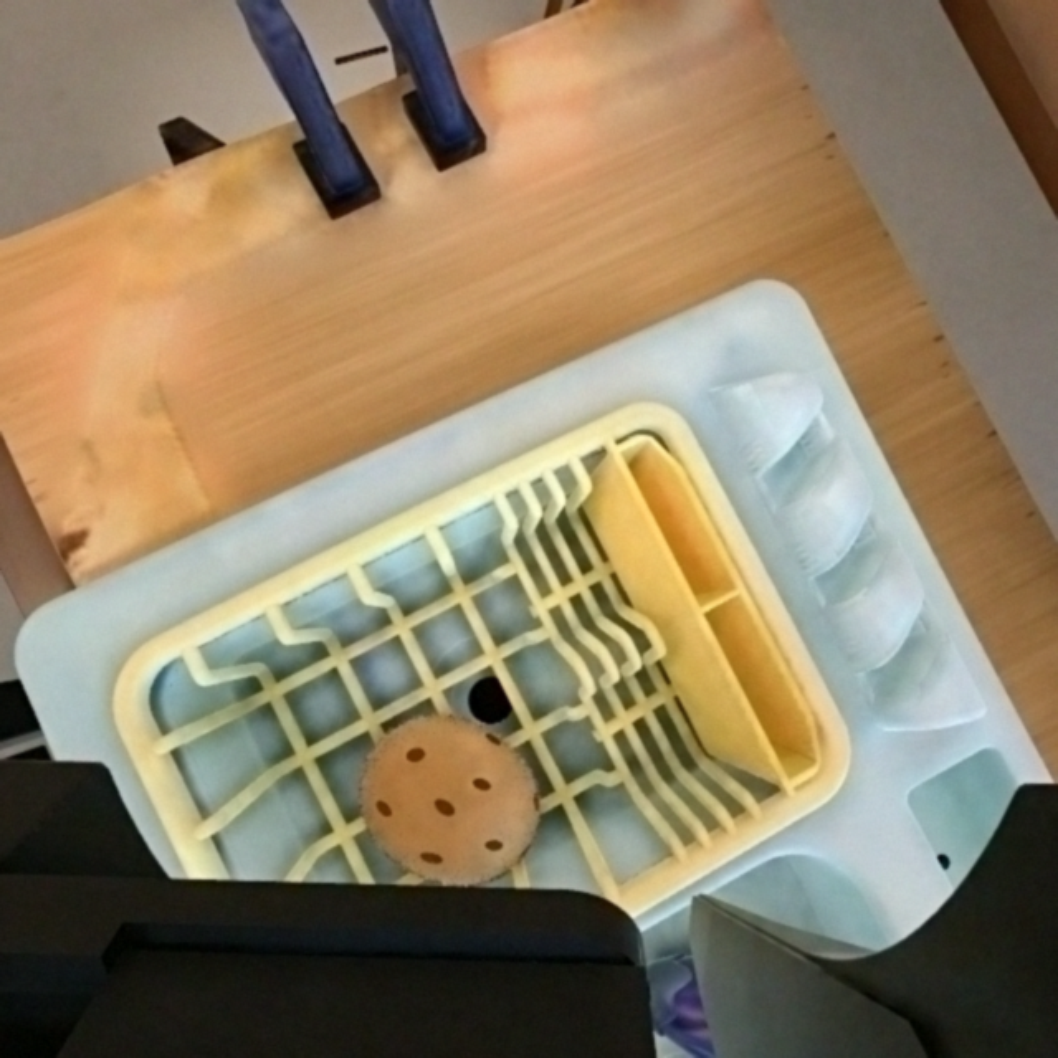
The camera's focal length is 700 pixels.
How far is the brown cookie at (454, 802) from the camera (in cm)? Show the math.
Physical span ≈ 6.0 cm
Edges: (363, 762), (533, 838)
Span in the image = sqrt((533 - 363)^2 + (838 - 762)^2) = 186 px
Depth = focal length * physical span / span in the image = 700 * 6.0 / 186 = 22.6 cm
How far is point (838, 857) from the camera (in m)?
0.208
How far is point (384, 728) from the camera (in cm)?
25.3
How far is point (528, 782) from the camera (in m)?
0.226
